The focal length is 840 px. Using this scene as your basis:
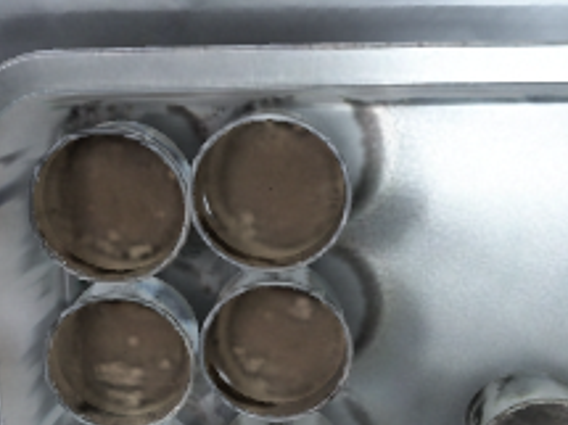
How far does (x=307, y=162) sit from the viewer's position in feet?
0.733

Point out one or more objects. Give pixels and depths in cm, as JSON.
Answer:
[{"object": "filled small cup", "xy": [130, 225], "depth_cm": 22.9}]

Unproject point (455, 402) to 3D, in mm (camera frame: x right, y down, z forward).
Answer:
(54, 60, 259)

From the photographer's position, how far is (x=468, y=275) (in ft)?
0.811

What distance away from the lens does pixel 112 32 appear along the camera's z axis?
0.766 feet

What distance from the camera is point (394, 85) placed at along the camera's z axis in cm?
19.5

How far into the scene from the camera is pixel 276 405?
24.0cm

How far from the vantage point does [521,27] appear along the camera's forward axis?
0.231 m

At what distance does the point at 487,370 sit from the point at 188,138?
115mm

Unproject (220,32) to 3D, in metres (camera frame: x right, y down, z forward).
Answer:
(-0.017, -0.049, 0.233)

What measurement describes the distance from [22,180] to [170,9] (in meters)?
0.061

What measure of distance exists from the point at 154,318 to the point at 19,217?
4.6 cm

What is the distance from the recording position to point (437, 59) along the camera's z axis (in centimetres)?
19.3

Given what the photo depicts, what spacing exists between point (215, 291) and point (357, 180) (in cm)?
5.4

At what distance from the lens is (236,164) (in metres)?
0.224
